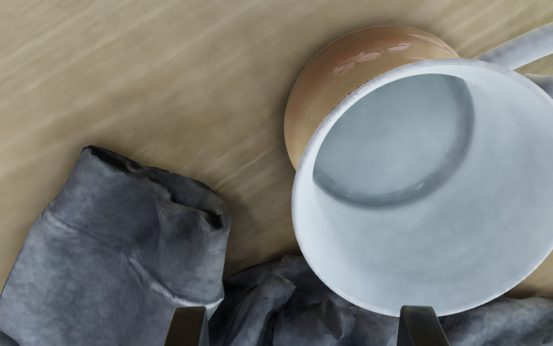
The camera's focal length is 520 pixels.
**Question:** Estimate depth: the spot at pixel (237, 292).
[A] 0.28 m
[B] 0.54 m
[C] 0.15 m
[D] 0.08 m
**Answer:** A

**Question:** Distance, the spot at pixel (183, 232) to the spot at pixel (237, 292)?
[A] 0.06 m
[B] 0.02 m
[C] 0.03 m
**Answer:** A

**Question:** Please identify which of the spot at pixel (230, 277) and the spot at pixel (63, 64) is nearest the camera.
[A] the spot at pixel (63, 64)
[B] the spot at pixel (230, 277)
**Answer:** A

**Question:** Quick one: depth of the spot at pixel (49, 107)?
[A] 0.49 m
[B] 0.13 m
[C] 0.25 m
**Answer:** C

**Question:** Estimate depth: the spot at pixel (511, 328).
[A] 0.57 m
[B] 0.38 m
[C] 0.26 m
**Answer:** C

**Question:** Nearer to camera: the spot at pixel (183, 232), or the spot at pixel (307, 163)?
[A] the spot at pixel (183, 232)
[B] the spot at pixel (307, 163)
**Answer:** B

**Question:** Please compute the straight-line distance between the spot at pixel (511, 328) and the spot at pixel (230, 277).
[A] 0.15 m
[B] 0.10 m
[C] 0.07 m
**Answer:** A

